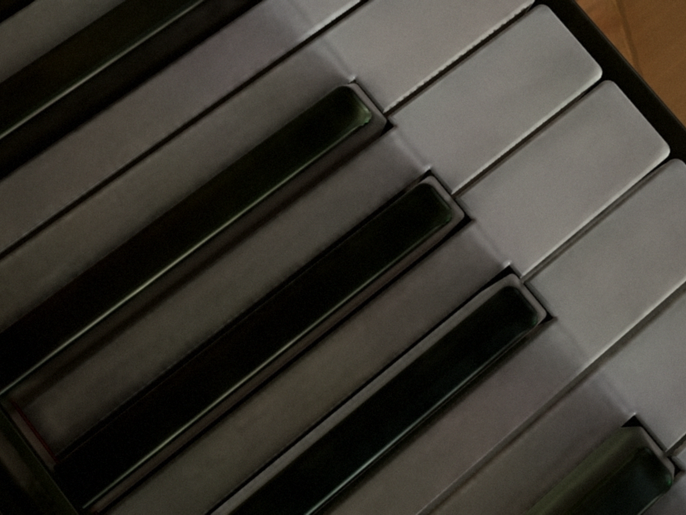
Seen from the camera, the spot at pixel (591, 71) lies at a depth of 20.7 cm.
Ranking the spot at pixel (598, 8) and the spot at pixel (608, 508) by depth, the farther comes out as the spot at pixel (598, 8).
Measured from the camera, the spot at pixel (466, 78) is 20.3 cm away.
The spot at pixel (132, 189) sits 18.8 cm from the camera.
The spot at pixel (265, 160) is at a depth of 18.1 cm.
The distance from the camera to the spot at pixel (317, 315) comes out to 17.6 cm.
